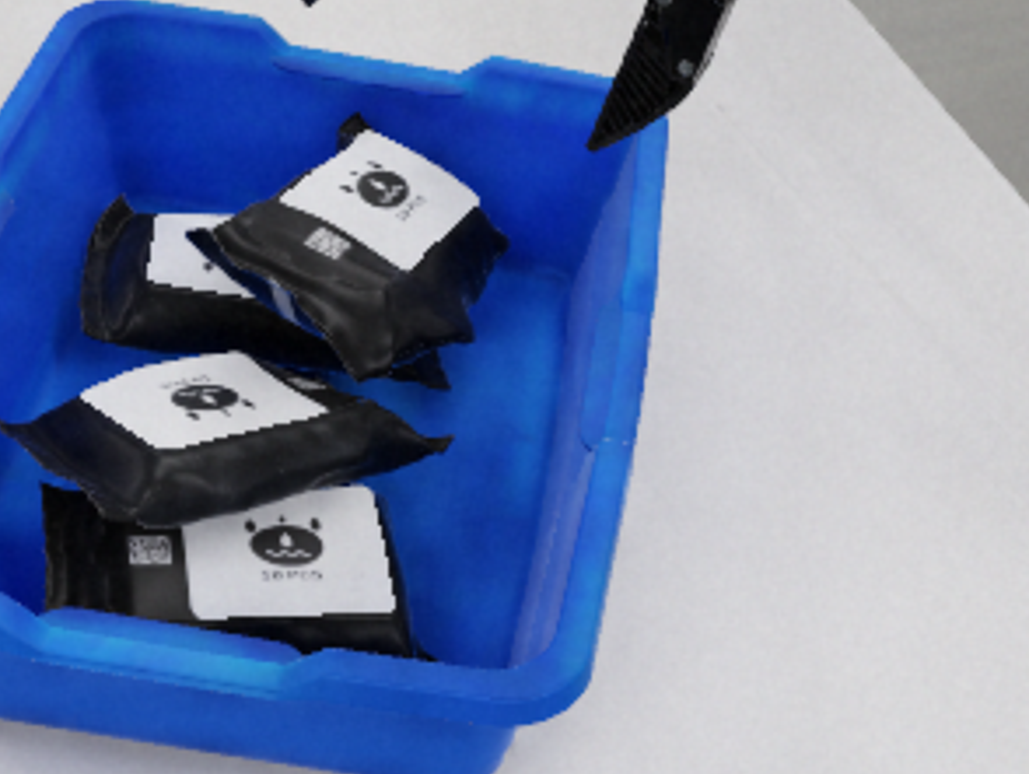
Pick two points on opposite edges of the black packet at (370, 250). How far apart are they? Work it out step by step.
True size ≈ 8.9 cm
Endpoints: (287, 182), (475, 336)
Size in the image = √((475 − 287)² + (336 − 182)²) = 243 px
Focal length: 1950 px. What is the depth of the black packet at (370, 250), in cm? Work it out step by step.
Distance = focal length × true size / size in the image = 1950 × 8.9 / 243 = 71.4 cm
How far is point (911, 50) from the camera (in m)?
2.441
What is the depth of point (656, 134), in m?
0.736
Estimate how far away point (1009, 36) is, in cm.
249.7
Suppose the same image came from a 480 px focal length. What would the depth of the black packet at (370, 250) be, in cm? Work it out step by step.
Distance = focal length × true size / size in the image = 480 × 8.9 / 243 = 17.6 cm
